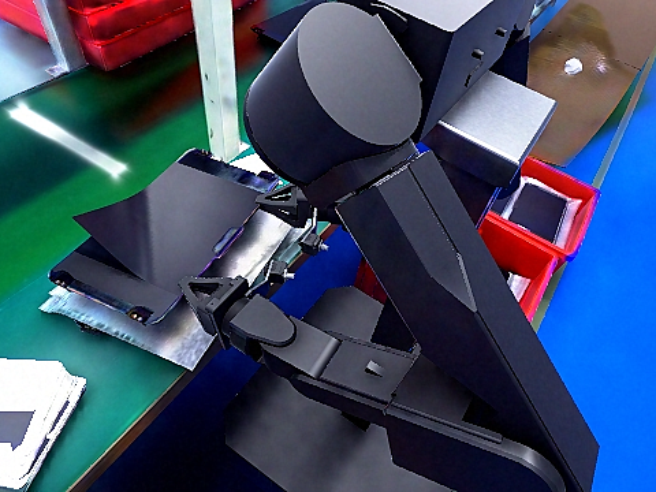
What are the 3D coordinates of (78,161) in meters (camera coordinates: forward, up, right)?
(0.949, 0.169, -0.499)

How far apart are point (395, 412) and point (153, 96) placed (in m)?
0.977

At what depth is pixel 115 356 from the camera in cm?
70.5

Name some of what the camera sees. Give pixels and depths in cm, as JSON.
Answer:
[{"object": "dark panel", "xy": [125, 294], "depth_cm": 64.6}, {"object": "upright post", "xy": [220, 134], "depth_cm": 93.4}, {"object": "large protective film", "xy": [172, 243], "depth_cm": 70.9}, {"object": "red crate", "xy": [582, 222], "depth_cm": 171.7}]

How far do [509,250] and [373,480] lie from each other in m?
0.976

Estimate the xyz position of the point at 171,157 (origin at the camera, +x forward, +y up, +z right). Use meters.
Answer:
(0.984, 0.187, -0.329)

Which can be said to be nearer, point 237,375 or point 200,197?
point 200,197

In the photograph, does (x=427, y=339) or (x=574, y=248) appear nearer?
(x=427, y=339)

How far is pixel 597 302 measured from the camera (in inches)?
72.88

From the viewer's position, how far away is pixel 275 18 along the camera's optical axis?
54.01 inches

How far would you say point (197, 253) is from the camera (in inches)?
27.43

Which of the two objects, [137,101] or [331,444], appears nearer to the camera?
[137,101]

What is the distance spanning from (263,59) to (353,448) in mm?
1080

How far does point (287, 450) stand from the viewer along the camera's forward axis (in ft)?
3.816

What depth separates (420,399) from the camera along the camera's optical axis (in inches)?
17.10

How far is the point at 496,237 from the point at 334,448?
0.975m

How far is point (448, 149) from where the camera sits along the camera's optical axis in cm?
49.3

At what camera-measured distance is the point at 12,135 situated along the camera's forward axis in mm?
975
